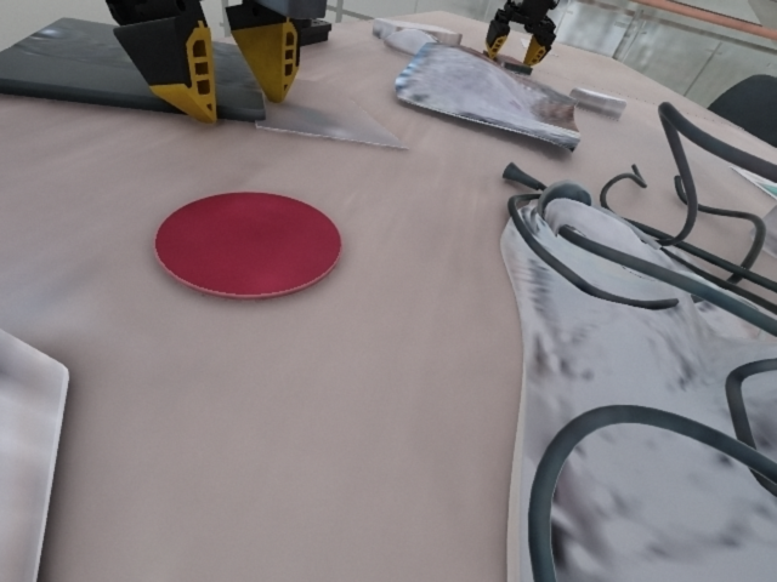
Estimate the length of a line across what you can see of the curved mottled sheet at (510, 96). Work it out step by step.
Real size ≈ 23.3 cm
Edge pixels: (408, 65), (573, 116)
Apparent size = √((573 - 408)² + (116 - 65)²) = 173 px
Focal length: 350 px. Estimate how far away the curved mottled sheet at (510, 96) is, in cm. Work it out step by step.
Distance from the camera = focal length × real size / apparent size = 350 × 23.3 / 173 = 47.1 cm
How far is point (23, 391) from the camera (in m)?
0.092
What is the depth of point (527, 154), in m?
0.372
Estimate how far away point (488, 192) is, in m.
0.282
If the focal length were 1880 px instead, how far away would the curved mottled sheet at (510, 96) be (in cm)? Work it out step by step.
Distance from the camera = focal length × real size / apparent size = 1880 × 23.3 / 173 = 253.2 cm
